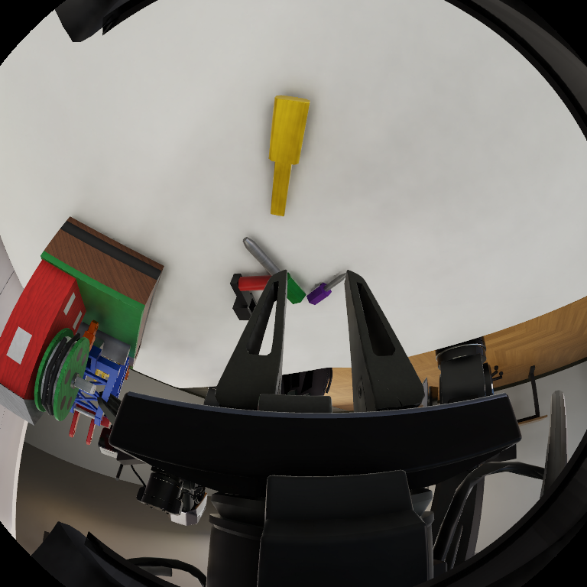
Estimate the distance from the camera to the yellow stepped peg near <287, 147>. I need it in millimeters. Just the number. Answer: 111
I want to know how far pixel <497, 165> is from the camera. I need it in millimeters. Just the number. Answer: 99
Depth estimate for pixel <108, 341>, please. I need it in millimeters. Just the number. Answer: 276
